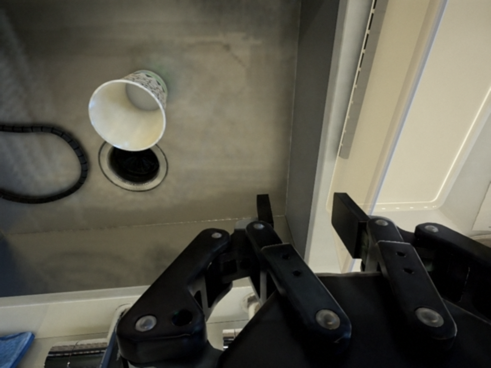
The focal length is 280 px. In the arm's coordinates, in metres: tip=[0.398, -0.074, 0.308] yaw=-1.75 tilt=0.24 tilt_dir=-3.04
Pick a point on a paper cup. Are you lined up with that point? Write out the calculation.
Paper cup: at (139, 124)
Spot straight below the gripper: (250, 82)
Error right in the image ≈ -0.165 m
Error up in the image ≈ -0.041 m
Image right, in the arm's axes = (cos(yaw), sin(yaw)) = (cos(-1.75), sin(-1.75)) = (-0.178, -0.984)
Image up, in the arm's axes = (-sin(yaw), cos(yaw)) = (0.984, -0.178)
Move = error right × image right + error up × image up = -0.165 × (-0.178, -0.984) + (-0.041) × (0.984, -0.178) = (-0.011, 0.170) m
Goal = tip + move = (0.398, -0.074) + (-0.011, 0.170) = (0.387, 0.096) m
Length of the move = √((-0.011)² + 0.170²) = 0.170 m
Lined up (within 0.02 m)? 0.170 ≥ 0.02, so no
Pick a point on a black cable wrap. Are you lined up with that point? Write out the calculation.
Black cable wrap: at (71, 143)
Spot straight below the gripper: (250, 82)
Error right in the image ≈ -0.292 m
Error up in the image ≈ -0.083 m
Image right, in the arm's axes = (cos(yaw), sin(yaw)) = (cos(-1.75), sin(-1.75)) = (-0.178, -0.984)
Image up, in the arm's axes = (-sin(yaw), cos(yaw)) = (0.984, -0.178)
Move = error right × image right + error up × image up = -0.292 × (-0.178, -0.984) + (-0.083) × (0.984, -0.178) = (-0.030, 0.302) m
Goal = tip + move = (0.398, -0.074) + (-0.030, 0.302) = (0.368, 0.228) m
Length of the move = √((-0.030)² + 0.302²) = 0.303 m
Lined up (within 0.02 m)? 0.303 ≥ 0.02, so no
